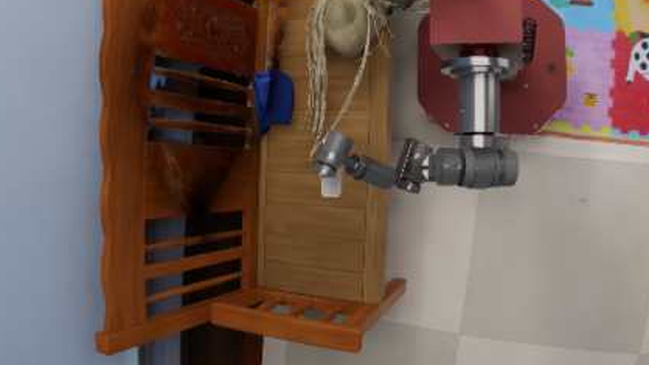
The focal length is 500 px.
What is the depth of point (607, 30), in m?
1.819
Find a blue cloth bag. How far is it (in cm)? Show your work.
Position in the image: (275, 98)
Opposite edges: (271, 70), (278, 124)
Size in pixels = √((278 − 271)² + (124 − 70)²) = 54 px
True size ≈ 20.0 cm
Depth = focal length × true size / size in pixels = 500 × 20.0 / 54 = 185.2 cm
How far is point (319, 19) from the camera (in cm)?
162.0
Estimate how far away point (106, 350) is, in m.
1.203
